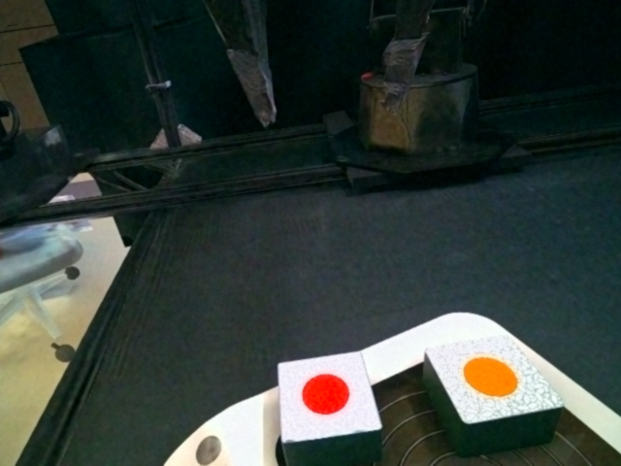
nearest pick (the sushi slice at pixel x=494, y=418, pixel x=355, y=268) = The sushi slice at pixel x=494, y=418
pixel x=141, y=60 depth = 0.55 metres
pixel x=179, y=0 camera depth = 0.51 metres
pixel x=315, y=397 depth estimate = 0.16 metres
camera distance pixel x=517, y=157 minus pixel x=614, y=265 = 0.13 metres
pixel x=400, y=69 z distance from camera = 0.17 metres
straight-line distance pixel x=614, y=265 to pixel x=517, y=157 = 0.16 metres
